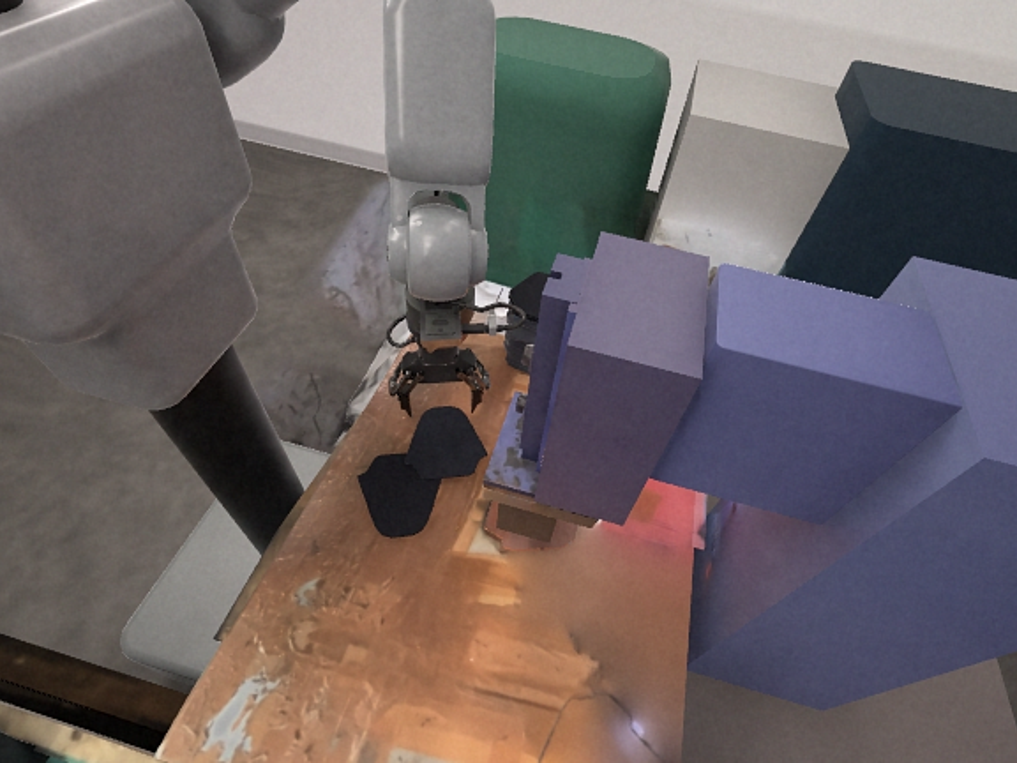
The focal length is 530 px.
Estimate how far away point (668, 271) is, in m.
0.41
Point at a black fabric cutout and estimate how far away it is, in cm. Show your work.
Position in the image: (382, 490)
Edge pixels: (374, 522), (415, 470)
Apparent size = √((415 - 374)² + (522 - 470)²) = 66 px
Real size ≈ 8.6 cm
Depth = focal length · real size / apparent size = 530 · 8.6 / 66 = 69.1 cm
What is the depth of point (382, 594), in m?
0.62
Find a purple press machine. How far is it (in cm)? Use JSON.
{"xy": [615, 334], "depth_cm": 35.6}
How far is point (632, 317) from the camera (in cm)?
36.8
